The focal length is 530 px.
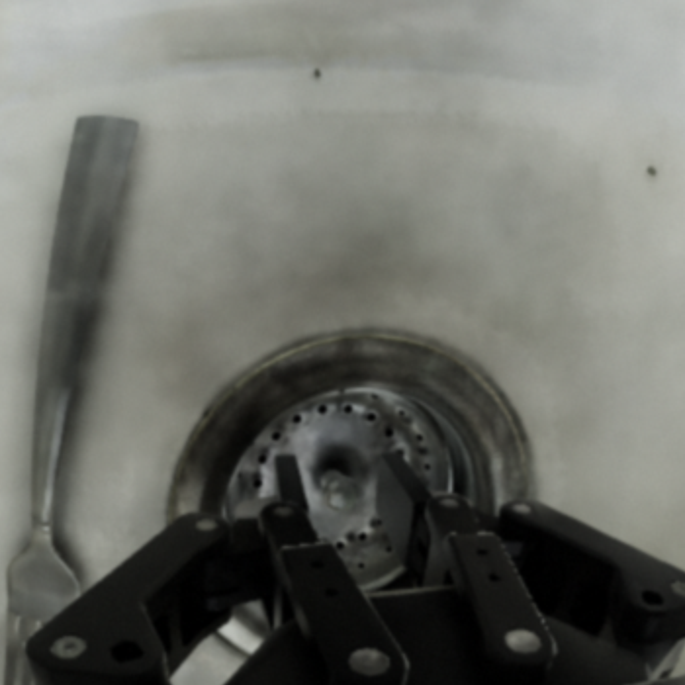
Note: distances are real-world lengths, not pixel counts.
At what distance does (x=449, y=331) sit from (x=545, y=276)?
0.038 m

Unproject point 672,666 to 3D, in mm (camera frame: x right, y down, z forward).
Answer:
(76, 66, 85)

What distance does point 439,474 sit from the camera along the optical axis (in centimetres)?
18.3

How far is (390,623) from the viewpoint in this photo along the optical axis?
85 millimetres

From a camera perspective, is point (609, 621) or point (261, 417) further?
point (261, 417)

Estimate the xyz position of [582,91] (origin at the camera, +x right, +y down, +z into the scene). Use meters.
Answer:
(0.089, -0.089, 0.162)

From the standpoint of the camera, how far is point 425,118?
0.151 m

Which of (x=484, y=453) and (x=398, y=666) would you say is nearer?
(x=398, y=666)

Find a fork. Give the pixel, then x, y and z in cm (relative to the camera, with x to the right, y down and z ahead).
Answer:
(81, 229), at (-6.9, -3.2, 12.7)

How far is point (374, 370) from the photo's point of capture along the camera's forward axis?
0.496 ft

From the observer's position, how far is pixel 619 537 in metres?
0.170

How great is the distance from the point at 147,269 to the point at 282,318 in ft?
0.131

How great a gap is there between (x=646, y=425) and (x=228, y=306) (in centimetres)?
15.2

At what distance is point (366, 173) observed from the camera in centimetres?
14.8

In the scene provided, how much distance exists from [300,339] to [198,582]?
71 mm

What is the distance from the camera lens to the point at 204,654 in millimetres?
143

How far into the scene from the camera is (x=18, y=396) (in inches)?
5.10

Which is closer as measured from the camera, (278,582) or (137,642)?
(137,642)
